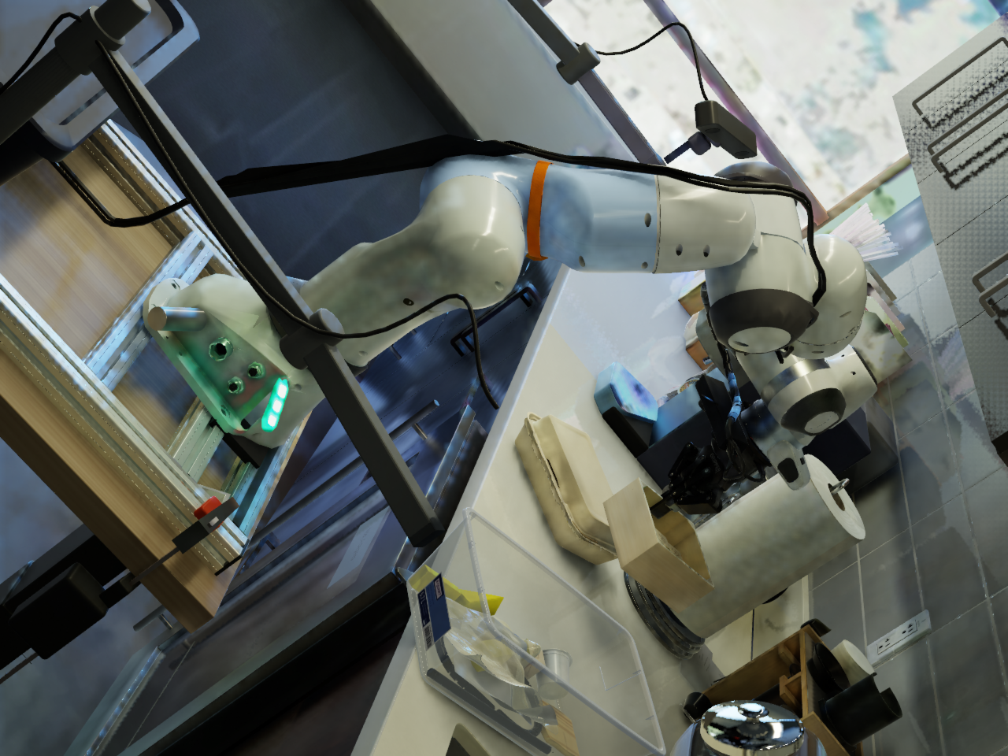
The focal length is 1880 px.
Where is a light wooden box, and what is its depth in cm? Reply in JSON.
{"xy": [651, 556], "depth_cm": 247.0}
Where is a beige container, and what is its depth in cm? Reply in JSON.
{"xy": [557, 490], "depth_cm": 262.3}
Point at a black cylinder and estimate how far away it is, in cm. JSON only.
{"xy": [850, 716], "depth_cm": 244.7}
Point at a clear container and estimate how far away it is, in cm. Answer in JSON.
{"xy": [608, 705], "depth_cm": 225.9}
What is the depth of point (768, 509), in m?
2.66
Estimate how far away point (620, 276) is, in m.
3.85
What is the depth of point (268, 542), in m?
3.30
